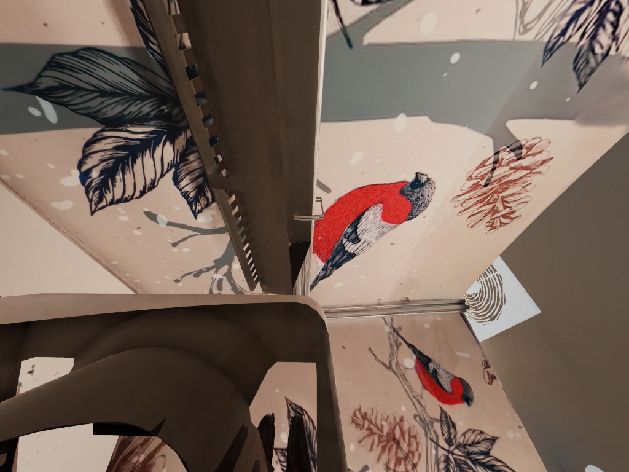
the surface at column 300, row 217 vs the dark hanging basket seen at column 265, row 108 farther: the surface at column 300, row 217
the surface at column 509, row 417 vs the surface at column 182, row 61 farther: the surface at column 509, row 417
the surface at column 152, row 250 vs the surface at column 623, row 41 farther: the surface at column 152, row 250
